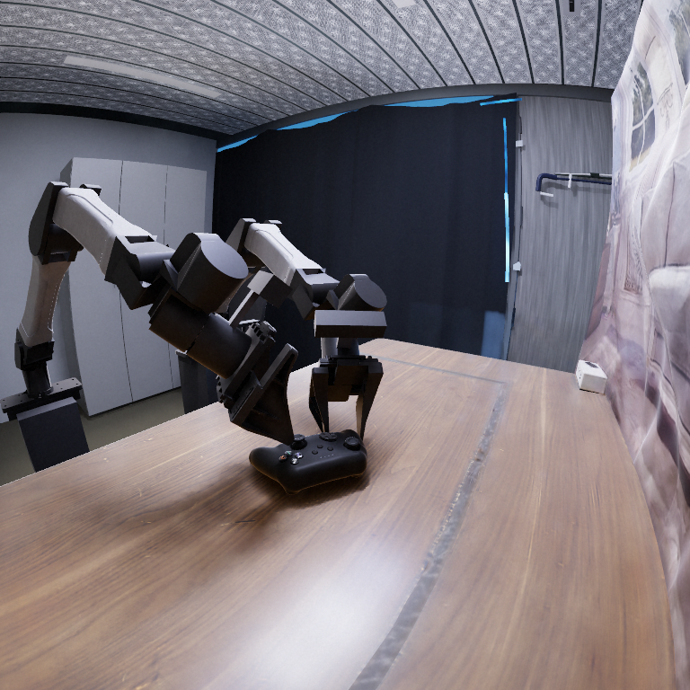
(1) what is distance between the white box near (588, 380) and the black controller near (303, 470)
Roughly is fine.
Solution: ~74 centimetres
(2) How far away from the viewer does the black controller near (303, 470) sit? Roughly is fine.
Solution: ~37 centimetres
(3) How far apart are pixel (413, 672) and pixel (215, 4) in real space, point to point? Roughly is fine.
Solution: ~212 centimetres
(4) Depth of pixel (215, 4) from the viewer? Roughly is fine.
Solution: ~98 centimetres
